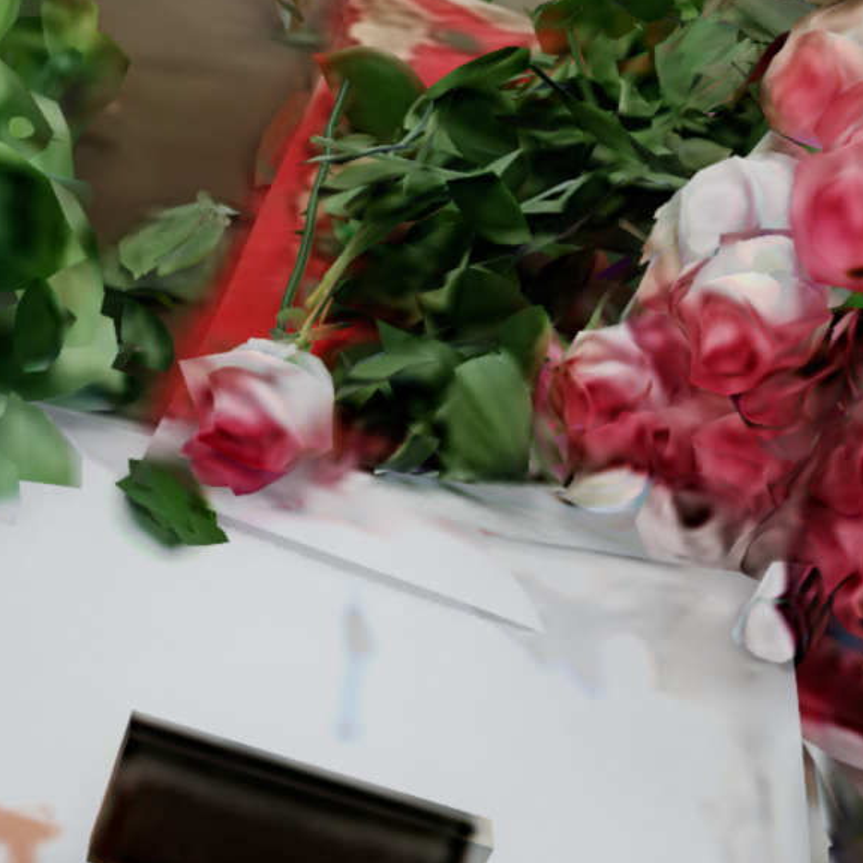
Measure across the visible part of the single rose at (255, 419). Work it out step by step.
True size ≈ 4.5 cm
Edges: (254, 492), (256, 352)
Size in the image = √((256 − 254)² + (492 − 352)²) = 140 px
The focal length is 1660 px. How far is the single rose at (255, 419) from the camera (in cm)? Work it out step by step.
Distance from the camera = focal length × true size / size in the image = 1660 × 4.5 / 140 = 53.4 cm
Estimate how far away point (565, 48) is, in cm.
78.8
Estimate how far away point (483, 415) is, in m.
0.553
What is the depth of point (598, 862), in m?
0.445
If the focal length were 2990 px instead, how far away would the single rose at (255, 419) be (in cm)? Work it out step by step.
Distance from the camera = focal length × true size / size in the image = 2990 × 4.5 / 140 = 96.1 cm
